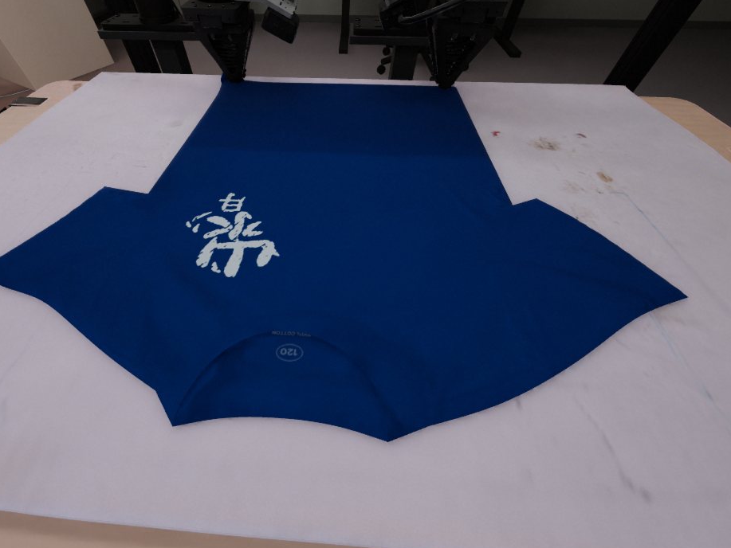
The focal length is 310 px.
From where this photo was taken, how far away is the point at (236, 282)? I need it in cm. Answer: 21 centimetres
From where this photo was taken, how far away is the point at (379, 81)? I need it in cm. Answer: 43 centimetres
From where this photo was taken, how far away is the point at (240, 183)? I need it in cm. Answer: 27 centimetres
